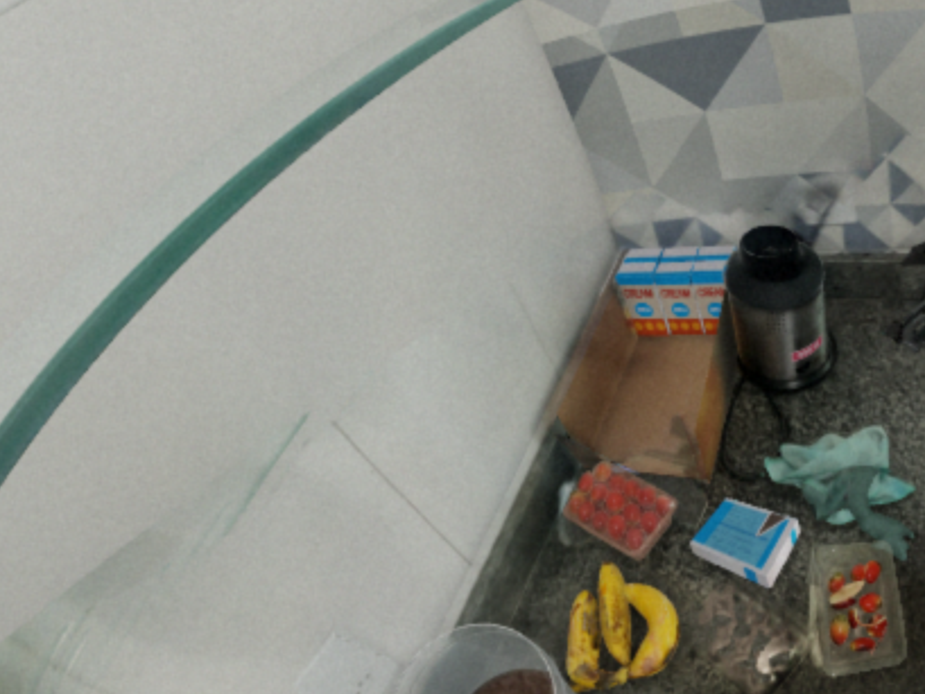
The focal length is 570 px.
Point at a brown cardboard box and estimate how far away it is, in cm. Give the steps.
Location: (668, 414)
Opposite edges: (579, 367), (732, 389)
Size in the image = sqrt((732 - 579)^2 + (389 - 367)^2) = 155 px
Real size ≈ 22.2 cm
Depth = focal length * real size / size in the image = 570 * 22.2 / 155 = 81.6 cm
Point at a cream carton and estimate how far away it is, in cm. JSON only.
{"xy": [645, 304], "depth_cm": 91.5}
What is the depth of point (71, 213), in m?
0.277
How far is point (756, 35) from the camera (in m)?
0.623
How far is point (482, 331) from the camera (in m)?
0.657
